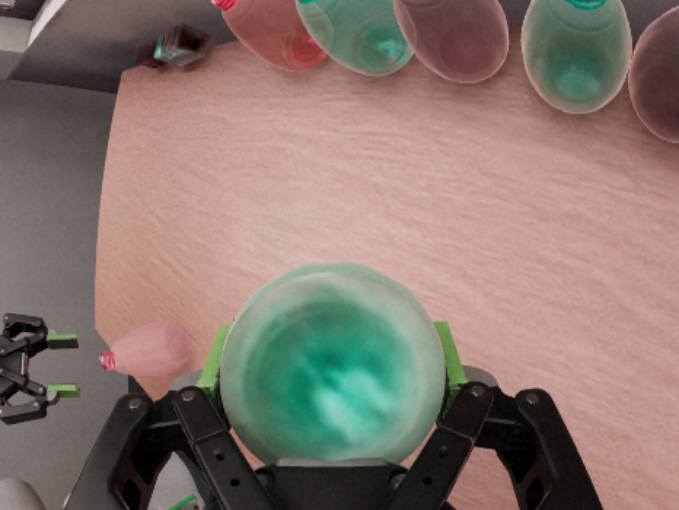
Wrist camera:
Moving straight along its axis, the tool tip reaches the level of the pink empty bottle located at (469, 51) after 131 mm.
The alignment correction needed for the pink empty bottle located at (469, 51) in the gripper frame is 94 mm right and 132 mm up.
